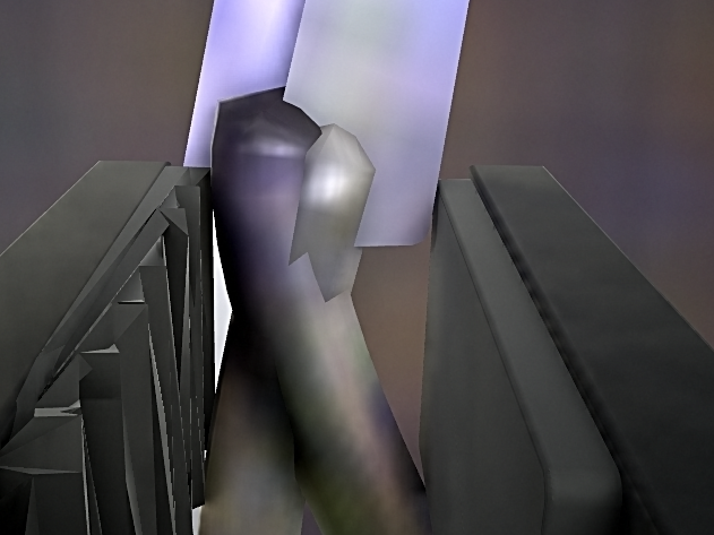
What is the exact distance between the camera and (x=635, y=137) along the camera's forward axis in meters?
0.183

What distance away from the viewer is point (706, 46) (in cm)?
18.0

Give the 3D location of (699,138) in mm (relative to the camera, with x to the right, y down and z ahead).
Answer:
(66, -25, 184)

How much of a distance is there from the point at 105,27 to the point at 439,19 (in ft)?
0.396

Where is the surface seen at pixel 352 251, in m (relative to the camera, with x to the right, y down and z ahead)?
(0.000, -0.001, 0.077)

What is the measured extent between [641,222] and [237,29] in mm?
129

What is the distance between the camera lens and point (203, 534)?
0.082 meters

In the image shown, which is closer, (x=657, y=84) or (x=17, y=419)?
(x=17, y=419)

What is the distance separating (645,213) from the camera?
0.186 m

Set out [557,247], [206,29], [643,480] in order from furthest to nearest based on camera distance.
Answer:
[206,29] → [557,247] → [643,480]

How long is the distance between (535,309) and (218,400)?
36 mm

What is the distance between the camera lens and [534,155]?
0.603ft

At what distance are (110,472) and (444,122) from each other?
4.2 cm

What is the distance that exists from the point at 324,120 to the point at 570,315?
3.2 cm

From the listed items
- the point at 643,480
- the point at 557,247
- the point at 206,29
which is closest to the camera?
the point at 643,480

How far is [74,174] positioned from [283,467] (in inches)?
4.75

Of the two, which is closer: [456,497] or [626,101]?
[456,497]

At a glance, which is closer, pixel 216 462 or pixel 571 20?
pixel 216 462

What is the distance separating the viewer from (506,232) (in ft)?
0.210

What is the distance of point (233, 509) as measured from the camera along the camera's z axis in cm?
7.9

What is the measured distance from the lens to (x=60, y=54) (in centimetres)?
17.8

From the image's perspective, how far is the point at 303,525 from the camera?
0.651 feet

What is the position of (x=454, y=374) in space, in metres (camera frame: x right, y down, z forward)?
(0.007, 0.008, 0.065)
